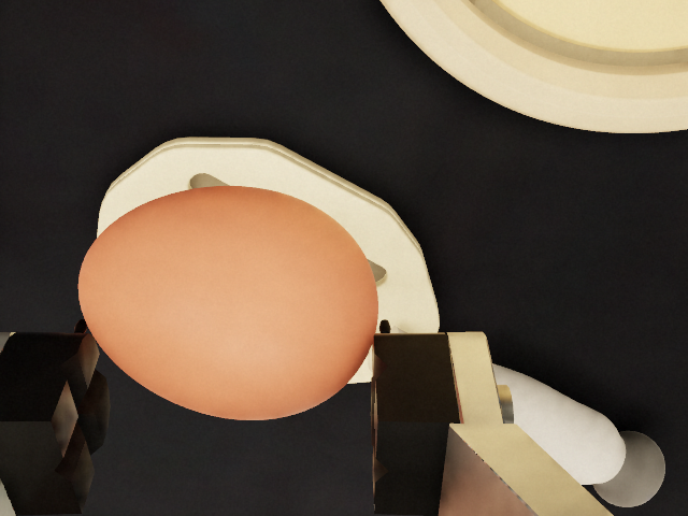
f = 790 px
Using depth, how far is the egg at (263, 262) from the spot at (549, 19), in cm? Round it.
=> 9 cm
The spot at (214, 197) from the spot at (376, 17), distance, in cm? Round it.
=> 8 cm
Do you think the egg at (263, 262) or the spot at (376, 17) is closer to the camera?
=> the egg at (263, 262)
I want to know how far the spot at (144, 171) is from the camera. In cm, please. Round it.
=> 17 cm
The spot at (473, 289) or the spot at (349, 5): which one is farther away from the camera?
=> the spot at (473, 289)
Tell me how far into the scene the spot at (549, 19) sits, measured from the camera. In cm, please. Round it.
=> 15 cm
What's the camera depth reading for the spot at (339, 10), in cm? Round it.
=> 16 cm
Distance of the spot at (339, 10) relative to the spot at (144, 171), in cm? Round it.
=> 5 cm
